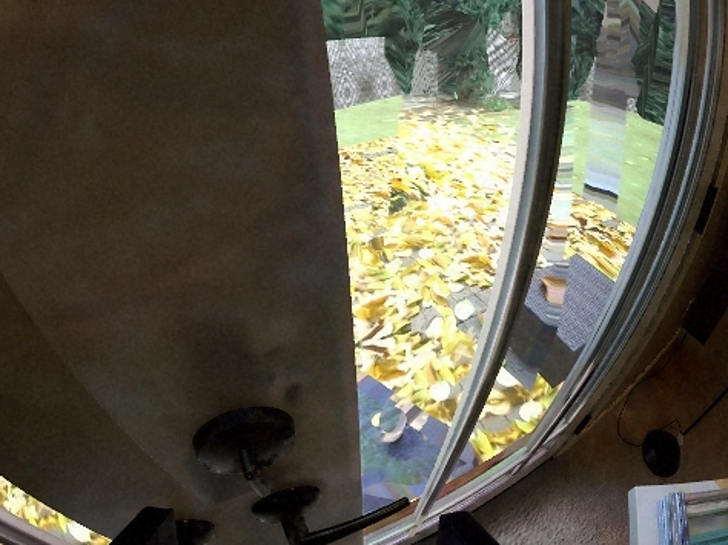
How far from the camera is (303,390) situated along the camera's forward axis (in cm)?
19.5

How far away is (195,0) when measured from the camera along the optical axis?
3.05 inches

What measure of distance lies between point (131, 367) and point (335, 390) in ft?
0.389

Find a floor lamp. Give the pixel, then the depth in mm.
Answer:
[667, 461], 954 mm

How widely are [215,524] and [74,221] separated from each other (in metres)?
0.311

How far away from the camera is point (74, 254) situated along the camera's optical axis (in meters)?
0.098

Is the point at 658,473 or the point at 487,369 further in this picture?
the point at 658,473

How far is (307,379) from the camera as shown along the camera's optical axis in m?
0.192

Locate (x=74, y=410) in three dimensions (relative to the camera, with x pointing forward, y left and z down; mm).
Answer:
(130, 144, 70)

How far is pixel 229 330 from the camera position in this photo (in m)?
0.149

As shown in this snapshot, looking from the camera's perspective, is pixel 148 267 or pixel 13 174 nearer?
pixel 13 174

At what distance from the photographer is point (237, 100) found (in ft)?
0.333

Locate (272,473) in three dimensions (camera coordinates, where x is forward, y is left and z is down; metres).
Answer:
(0.239, 0.066, 0.154)

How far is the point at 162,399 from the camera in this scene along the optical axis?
15.2 centimetres

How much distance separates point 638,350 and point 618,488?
68.6cm

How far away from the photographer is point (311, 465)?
256 mm

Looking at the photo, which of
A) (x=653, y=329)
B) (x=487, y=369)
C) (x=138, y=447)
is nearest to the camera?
(x=138, y=447)

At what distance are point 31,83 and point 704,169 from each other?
0.762m
